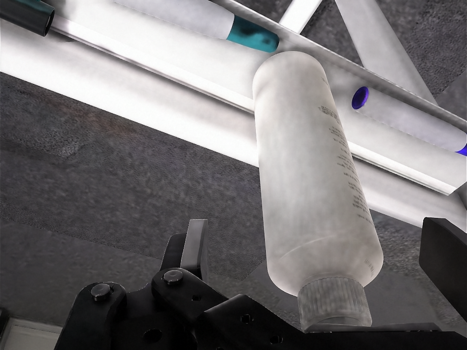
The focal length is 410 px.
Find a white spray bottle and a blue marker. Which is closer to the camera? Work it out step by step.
White spray bottle: at (314, 241), depth ~ 15.5 cm
Blue marker: at (412, 126), depth ~ 27.7 cm
Compare the depths: 15.5 < 27.7
Closer to the camera: white spray bottle
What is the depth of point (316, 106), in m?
0.212
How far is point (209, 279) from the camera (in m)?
1.965
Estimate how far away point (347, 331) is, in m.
0.097
